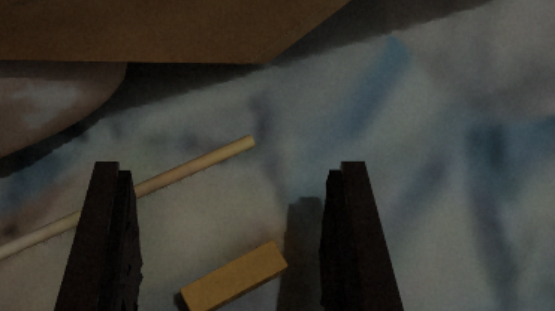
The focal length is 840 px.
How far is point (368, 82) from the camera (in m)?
0.175
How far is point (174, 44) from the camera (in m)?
0.146
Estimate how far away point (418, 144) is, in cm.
17.2
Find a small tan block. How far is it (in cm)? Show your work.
Pixel: (199, 305)
Edges: (187, 305), (282, 254)
Size in the image = sqrt((282 - 187)^2 + (305 - 254)^2) = 108 px
True size ≈ 2.0 cm
Distance from the camera = focal length * true size / size in the image = 840 * 2.0 / 108 = 15.6 cm
